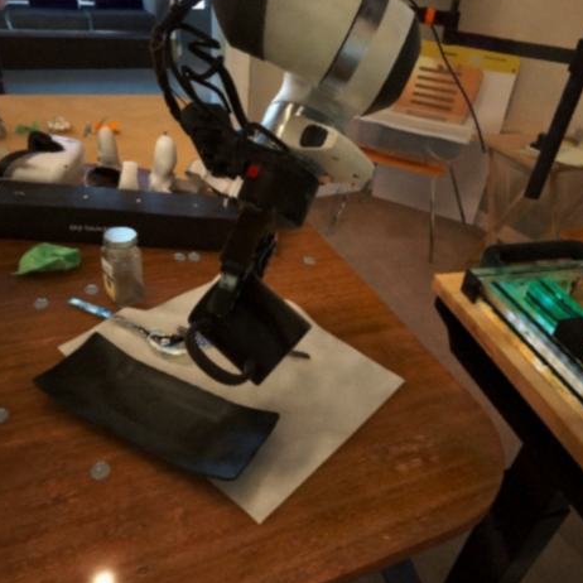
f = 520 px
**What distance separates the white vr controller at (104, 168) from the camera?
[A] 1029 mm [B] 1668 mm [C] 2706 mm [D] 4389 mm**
A

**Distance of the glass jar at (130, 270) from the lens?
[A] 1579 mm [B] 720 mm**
B

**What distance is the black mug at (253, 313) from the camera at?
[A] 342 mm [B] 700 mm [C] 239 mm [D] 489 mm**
D

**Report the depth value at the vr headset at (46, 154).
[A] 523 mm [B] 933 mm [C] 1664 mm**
B

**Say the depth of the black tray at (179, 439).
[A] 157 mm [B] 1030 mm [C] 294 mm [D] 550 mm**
D

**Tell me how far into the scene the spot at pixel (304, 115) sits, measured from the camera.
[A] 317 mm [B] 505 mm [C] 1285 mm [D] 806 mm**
B

